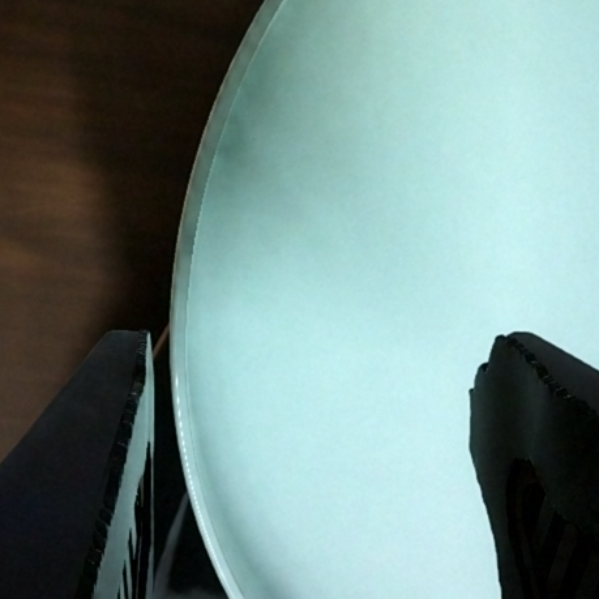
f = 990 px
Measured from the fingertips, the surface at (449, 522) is 0.105 metres away.
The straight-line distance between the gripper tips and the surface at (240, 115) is 0.070 metres.
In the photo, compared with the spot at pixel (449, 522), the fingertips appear higher.
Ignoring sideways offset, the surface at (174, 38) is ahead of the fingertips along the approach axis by 0.107 metres.
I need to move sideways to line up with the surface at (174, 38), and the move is 0.015 metres left.
